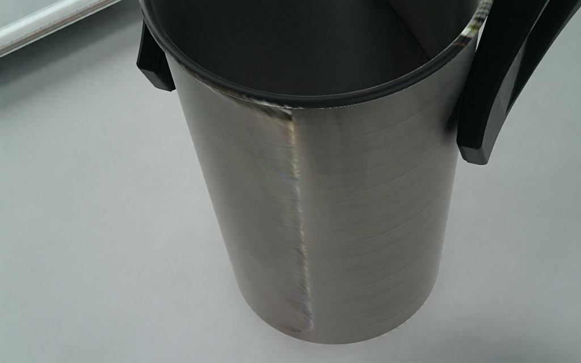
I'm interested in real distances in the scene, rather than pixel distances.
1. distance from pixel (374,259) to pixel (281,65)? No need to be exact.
7 cm
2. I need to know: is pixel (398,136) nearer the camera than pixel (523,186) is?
yes
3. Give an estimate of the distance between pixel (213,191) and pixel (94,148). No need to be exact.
14 cm
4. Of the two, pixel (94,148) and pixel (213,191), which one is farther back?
pixel (94,148)
